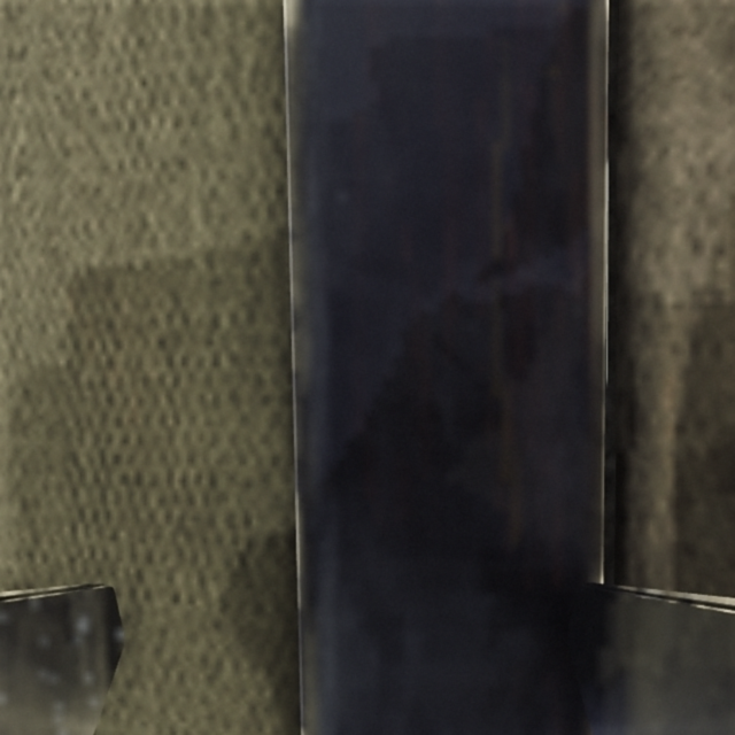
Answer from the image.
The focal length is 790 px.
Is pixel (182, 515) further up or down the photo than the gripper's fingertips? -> up
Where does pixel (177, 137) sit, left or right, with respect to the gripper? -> left
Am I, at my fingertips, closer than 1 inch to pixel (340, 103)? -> no
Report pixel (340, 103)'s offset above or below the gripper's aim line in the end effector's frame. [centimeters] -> up 6.5 centimeters
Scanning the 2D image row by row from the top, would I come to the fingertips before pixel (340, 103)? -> no
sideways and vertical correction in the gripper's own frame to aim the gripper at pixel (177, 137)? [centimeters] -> left 3.0 centimeters and up 5.5 centimeters
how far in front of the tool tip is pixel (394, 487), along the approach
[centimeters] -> 1.0 centimeters
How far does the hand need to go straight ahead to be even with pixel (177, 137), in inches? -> 2.2 inches
